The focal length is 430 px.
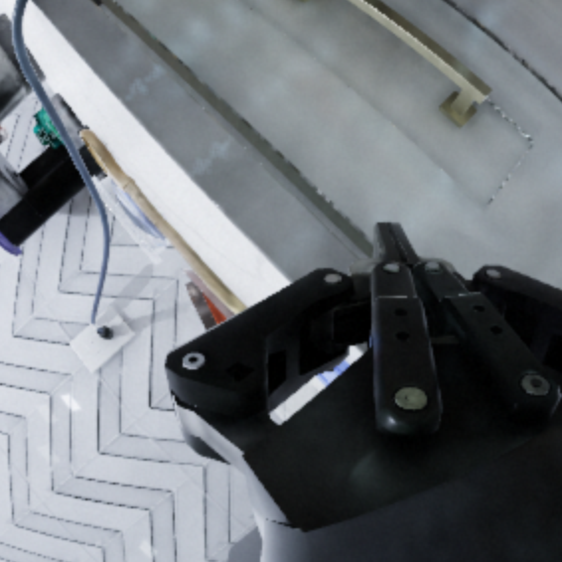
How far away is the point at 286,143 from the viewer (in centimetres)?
22.2

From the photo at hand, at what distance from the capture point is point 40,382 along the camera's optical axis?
774 millimetres

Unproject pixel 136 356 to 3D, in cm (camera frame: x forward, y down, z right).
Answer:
(79.6, 15.1, -27.8)

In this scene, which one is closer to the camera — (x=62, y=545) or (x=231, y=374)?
(x=231, y=374)

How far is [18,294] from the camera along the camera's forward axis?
80.2 centimetres

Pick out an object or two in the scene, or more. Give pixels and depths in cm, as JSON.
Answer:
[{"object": "dark cable", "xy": [18, 8], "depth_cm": 20.6}]

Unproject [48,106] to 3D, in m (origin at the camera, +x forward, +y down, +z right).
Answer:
(0.298, -0.136, -0.195)

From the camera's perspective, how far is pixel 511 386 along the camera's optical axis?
2.82 inches

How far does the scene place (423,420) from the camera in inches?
2.67

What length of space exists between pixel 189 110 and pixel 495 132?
184 mm

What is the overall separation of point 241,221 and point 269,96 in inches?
3.34

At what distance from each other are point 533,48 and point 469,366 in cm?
28.7

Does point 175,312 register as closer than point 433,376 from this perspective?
No

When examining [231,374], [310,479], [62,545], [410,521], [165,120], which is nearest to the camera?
[410,521]

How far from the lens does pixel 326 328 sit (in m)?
0.121

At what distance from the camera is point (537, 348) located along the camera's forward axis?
107mm

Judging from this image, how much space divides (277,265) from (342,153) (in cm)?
7.7

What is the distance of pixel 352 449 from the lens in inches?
2.80
